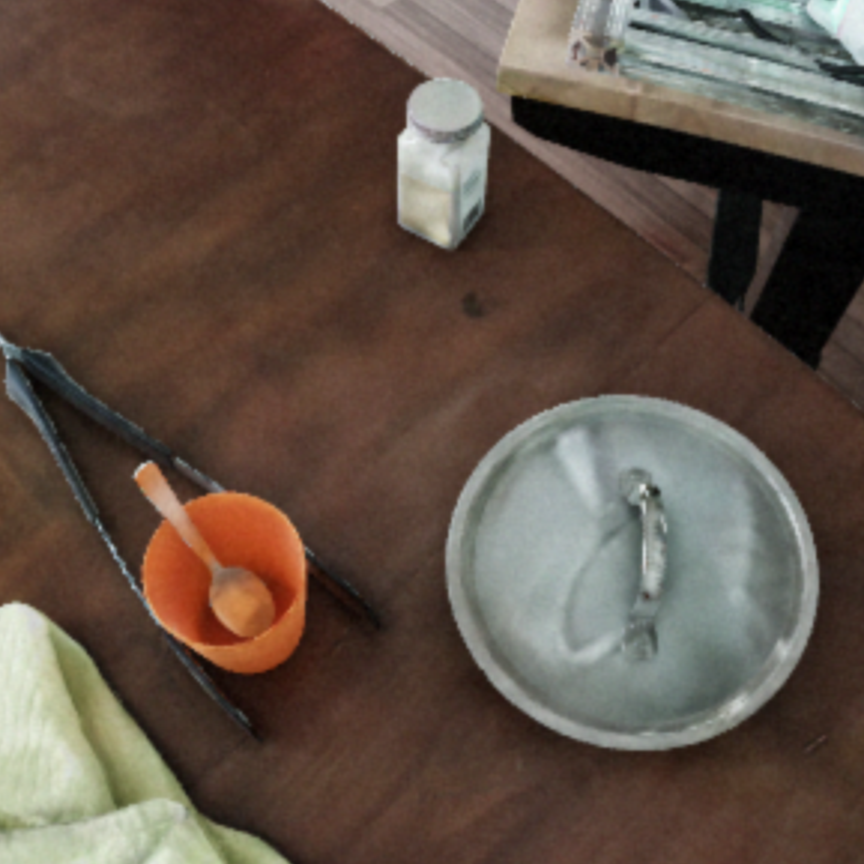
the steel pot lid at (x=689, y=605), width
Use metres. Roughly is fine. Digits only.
0.19
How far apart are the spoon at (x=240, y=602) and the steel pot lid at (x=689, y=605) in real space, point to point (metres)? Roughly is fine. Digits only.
0.23
